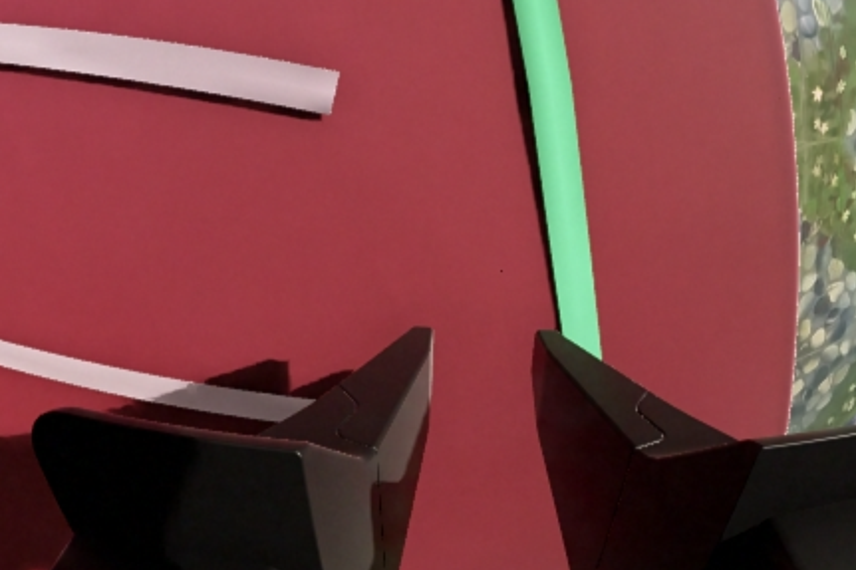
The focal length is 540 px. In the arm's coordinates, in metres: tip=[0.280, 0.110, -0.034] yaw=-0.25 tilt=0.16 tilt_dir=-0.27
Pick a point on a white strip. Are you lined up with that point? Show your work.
White strip: at (223, 82)
Where the gripper would land: (462, 301)
Offset right in the image ~ -0.055 m
Offset up in the image ~ 0.055 m
Image right, in the arm's axes = (cos(yaw), sin(yaw)) = (cos(-0.25), sin(-0.25)) = (0.969, -0.247)
Image up, in the arm's axes = (-sin(yaw), cos(yaw)) = (0.247, 0.969)
Move = offset right * image right + offset up * image up = -0.055 * (0.969, -0.247) + 0.055 * (0.247, 0.969) = (-0.040, 0.067) m
Target = tip + move = (0.280, 0.110) + (-0.040, 0.067) = (0.240, 0.177) m
Distance to move = sqrt((-0.040)**2 + 0.067**2) = 0.078 m
Lined up (within 0.02 m)? 0.078 >= 0.02, so no
